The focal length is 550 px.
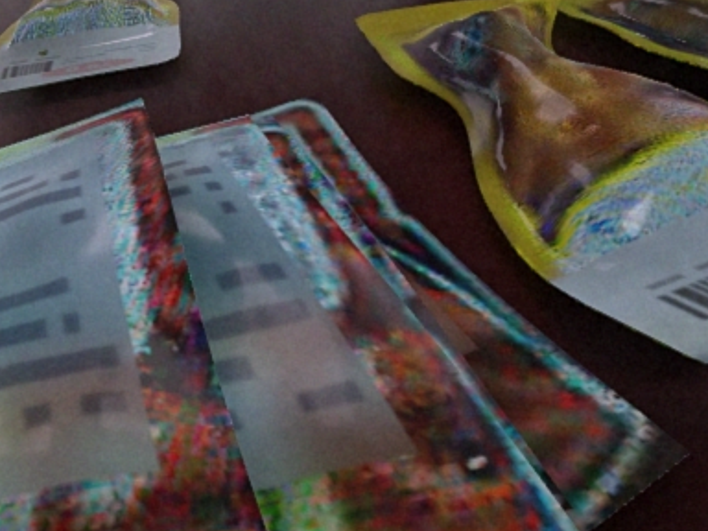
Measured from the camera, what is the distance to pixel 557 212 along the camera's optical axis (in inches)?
5.21

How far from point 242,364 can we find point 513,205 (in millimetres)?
84

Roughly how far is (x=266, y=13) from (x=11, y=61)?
106 millimetres

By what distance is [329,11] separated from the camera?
0.245 m

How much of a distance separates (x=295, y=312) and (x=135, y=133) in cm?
6.4

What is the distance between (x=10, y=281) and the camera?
0.321 feet

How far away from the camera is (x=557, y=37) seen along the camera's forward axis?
0.216m

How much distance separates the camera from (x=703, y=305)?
10.7 cm

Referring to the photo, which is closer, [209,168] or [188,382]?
[188,382]

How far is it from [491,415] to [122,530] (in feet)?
0.190

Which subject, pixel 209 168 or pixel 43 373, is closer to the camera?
pixel 43 373

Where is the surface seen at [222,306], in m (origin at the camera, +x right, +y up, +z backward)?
(-0.025, -0.008, -0.100)

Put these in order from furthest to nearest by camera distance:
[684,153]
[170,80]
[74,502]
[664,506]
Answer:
[170,80], [684,153], [664,506], [74,502]

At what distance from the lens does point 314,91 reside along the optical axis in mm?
198

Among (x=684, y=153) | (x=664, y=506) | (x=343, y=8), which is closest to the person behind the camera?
(x=664, y=506)

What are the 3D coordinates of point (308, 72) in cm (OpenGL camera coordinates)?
(-1.8, 7.2, -20.8)

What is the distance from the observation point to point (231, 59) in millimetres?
219

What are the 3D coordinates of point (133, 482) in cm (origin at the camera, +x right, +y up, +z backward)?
(-3.1, -3.1, -7.4)

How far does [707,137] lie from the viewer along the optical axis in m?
0.130

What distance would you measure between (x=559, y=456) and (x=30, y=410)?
86 mm

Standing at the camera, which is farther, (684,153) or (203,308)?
(684,153)

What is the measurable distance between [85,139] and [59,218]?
35 millimetres

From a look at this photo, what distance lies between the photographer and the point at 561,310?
0.410 ft
